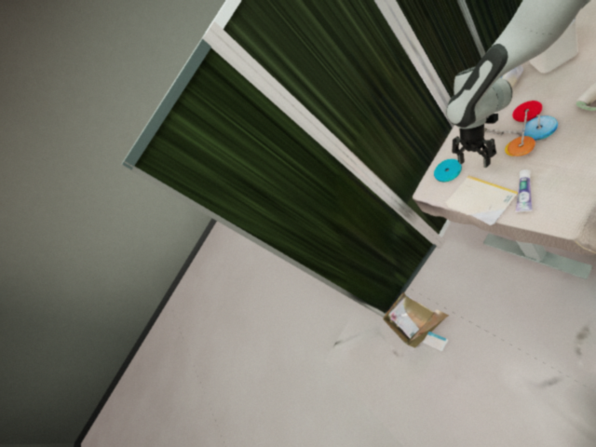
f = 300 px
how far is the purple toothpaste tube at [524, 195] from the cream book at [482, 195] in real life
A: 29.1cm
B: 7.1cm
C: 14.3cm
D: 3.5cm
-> C
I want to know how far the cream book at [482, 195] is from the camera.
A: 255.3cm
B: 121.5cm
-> B
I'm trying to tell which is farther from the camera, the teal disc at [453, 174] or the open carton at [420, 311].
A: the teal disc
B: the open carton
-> B
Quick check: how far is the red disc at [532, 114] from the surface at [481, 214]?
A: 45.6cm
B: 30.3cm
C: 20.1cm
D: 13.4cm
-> A
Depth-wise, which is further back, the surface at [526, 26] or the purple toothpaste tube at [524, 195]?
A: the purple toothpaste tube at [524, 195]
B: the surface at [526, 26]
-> A
